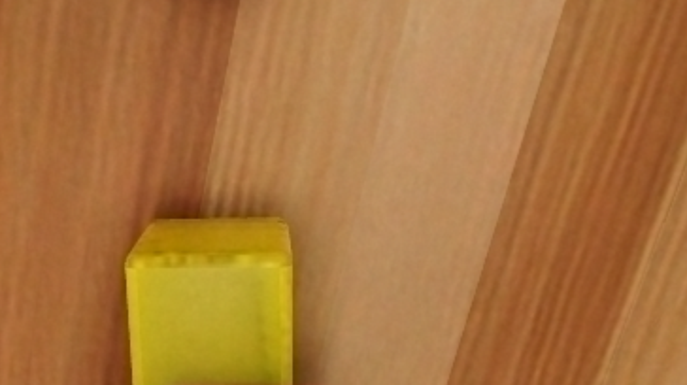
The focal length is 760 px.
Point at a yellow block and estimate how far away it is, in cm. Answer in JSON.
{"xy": [221, 268], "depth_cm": 12.9}
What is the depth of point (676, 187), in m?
0.15
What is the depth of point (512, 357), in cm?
16.3
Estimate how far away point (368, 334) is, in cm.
16.3
